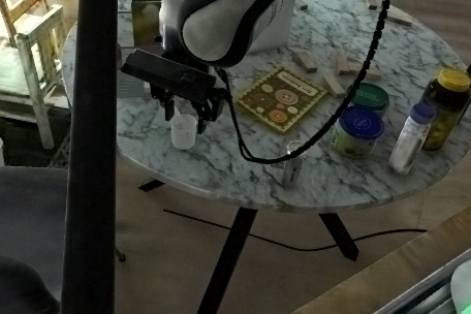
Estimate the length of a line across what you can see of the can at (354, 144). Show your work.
True span ≈ 8.4 cm
Edges: (333, 133), (371, 153)
Apparent span = √((371 − 333)² + (153 − 133)²) = 43 px
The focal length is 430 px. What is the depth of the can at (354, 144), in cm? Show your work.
Distance from the camera = focal length × true span ÷ apparent span = 430 × 8.4 ÷ 43 = 84.0 cm
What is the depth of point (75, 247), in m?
0.184
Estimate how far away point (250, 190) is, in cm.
75.4
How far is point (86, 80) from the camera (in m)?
0.220
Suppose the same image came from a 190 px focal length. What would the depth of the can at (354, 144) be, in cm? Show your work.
Distance from the camera = focal length × true span ÷ apparent span = 190 × 8.4 ÷ 43 = 37.1 cm
